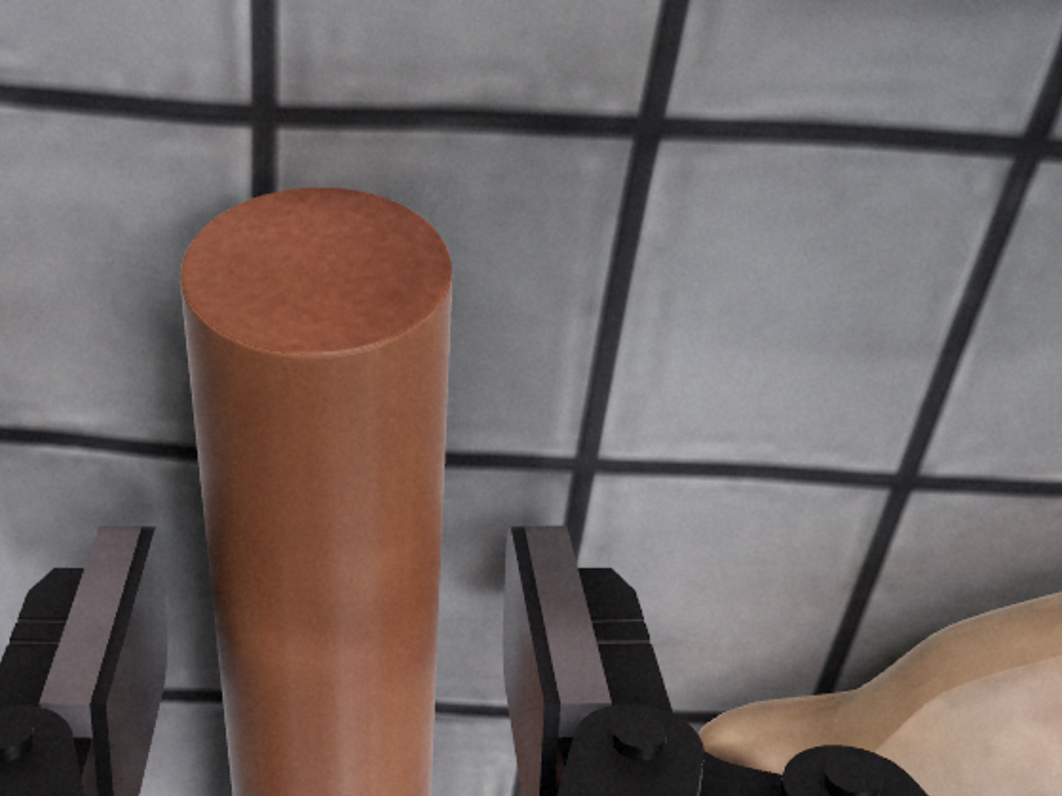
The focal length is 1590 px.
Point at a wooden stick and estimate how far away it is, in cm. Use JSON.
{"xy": [339, 405], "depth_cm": 14.5}
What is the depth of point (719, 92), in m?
0.155
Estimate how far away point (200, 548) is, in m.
0.198
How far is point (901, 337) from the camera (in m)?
0.175
